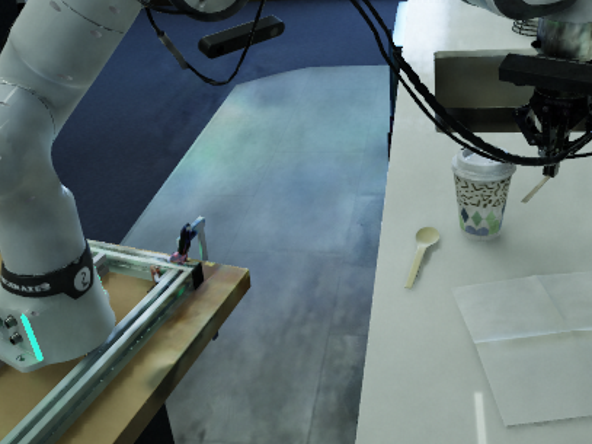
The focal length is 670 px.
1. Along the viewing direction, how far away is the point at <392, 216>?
43 inches
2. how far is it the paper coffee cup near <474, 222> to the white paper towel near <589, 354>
11 inches
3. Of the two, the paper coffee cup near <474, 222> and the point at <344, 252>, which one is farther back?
the point at <344, 252>
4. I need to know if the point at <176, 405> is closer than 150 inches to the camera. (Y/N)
Y
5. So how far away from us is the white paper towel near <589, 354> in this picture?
31 inches
